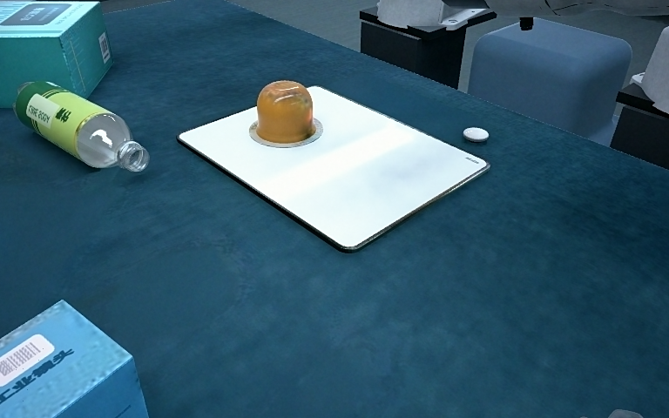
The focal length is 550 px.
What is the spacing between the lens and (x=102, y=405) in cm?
27.8

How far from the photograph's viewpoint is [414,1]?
0.948 meters

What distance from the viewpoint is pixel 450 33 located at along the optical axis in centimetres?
100.4

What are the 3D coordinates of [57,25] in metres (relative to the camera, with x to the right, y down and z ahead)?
(-0.351, -0.233, 0.695)

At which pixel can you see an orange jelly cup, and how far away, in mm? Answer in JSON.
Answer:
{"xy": [298, 129], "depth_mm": 624}

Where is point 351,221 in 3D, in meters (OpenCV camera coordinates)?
(0.016, 0.012, 0.508)

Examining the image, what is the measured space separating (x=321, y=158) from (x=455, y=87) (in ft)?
1.908

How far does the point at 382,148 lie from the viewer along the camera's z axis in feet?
2.036

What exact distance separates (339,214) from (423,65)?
56.6 centimetres

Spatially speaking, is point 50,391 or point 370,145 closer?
point 50,391

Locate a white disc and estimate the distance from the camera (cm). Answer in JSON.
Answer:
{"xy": [482, 136], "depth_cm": 63.7}

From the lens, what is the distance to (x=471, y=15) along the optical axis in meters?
1.008

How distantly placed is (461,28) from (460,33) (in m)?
0.031

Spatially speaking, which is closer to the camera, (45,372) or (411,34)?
(45,372)

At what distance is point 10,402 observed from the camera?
0.854 feet

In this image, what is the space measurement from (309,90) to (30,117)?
13.43 inches

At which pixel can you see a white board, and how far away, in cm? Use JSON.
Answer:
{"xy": [385, 157], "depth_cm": 60.5}

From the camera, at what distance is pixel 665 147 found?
2.330ft

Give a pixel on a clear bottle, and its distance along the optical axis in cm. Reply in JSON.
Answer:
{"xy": [91, 135], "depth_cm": 55.3}

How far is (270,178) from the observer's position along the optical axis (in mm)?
569

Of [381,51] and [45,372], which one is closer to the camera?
[45,372]
